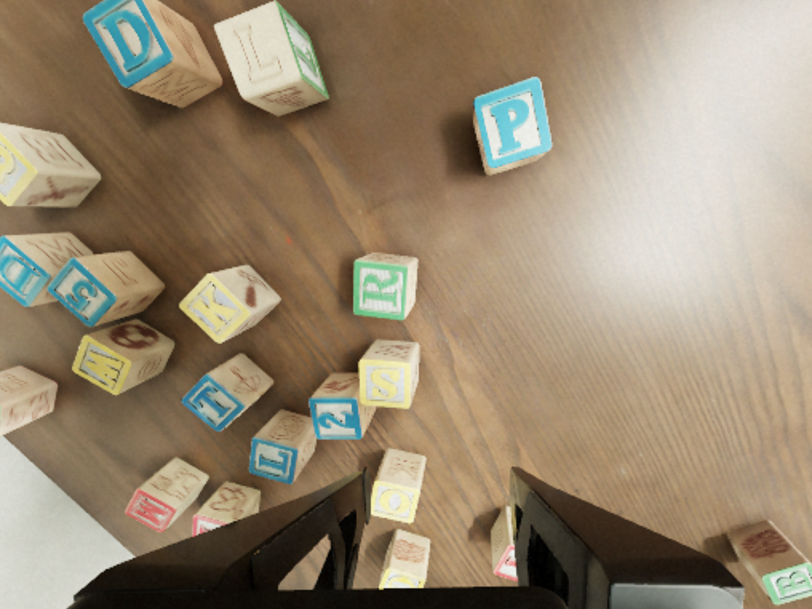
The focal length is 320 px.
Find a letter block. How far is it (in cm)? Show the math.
Pixel: (394, 293)
Endpoints: (385, 254), (385, 317)
Span in the image = 317 - 254 = 63 px
Physical span ≈ 3.6 cm
Distance from the camera = focal length × physical span / span in the image = 320 × 3.6 / 63 = 18.3 cm
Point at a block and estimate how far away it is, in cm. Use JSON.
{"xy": [93, 277], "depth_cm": 17.6}
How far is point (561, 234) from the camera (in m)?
0.183
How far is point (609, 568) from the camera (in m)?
0.049
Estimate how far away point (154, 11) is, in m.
0.141
